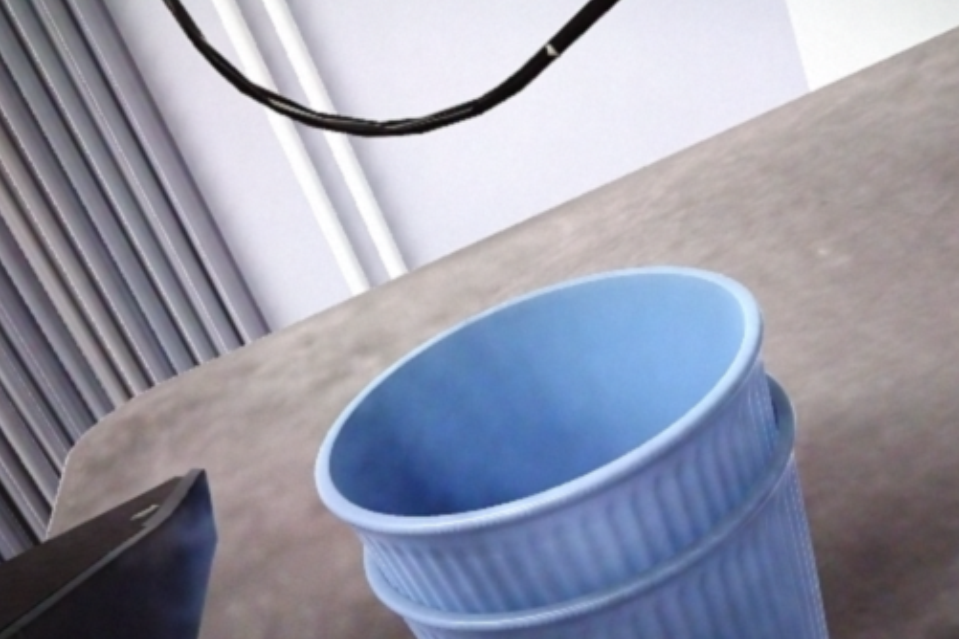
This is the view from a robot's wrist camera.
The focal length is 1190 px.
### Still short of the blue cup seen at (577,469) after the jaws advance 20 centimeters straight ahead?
Nope

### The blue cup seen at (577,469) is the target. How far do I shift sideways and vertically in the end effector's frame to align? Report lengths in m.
Move 0.006 meters left and 0.053 meters down.

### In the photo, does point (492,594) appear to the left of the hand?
Yep

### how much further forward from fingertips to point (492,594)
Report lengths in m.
Estimated 0.036 meters.

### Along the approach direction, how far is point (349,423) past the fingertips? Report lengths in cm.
I'd say 8.0 centimeters.

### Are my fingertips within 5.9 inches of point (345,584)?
Nope

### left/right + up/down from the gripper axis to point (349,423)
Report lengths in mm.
You'd move 48 millimeters left and 29 millimeters down.

